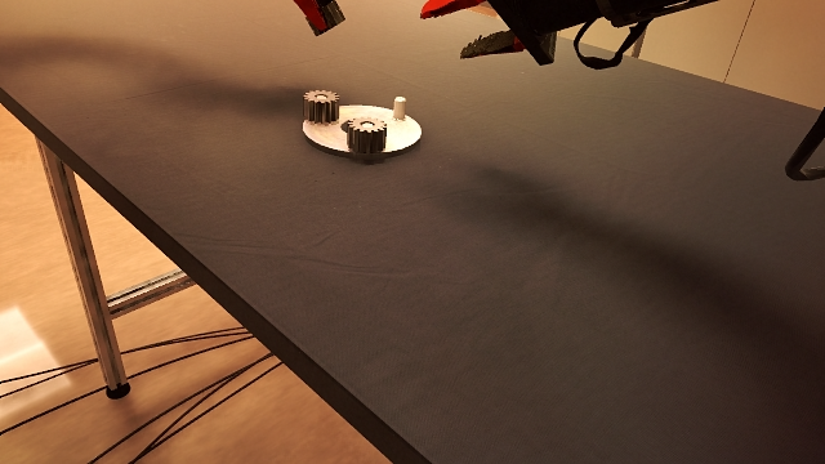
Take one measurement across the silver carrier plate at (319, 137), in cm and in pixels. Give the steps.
True size ≈ 13.7 cm
Edge pixels: (306, 141), (417, 123)
Size in the image = √((417 - 306)² + (141 - 123)²) = 112 px
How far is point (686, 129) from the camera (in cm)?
79.3
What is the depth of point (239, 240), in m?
0.499
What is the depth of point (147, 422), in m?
1.398
